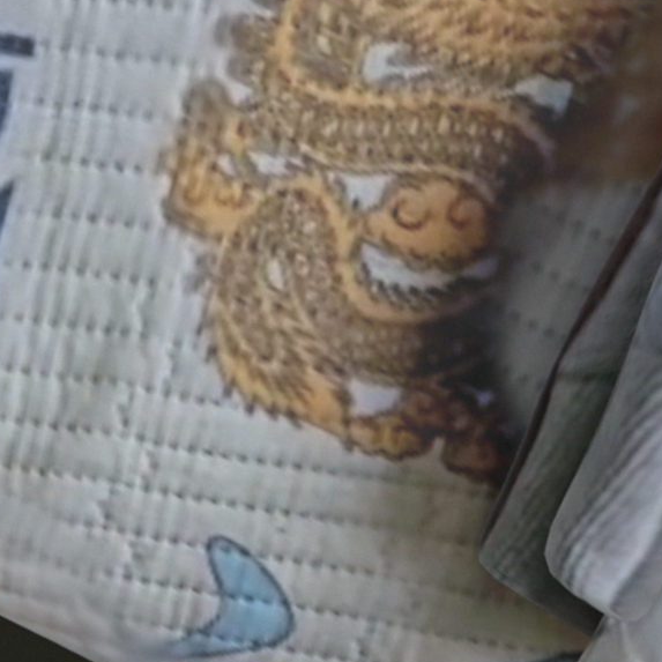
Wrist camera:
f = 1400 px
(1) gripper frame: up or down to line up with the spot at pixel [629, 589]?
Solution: down
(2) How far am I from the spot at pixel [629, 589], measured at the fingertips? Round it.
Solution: 20 cm
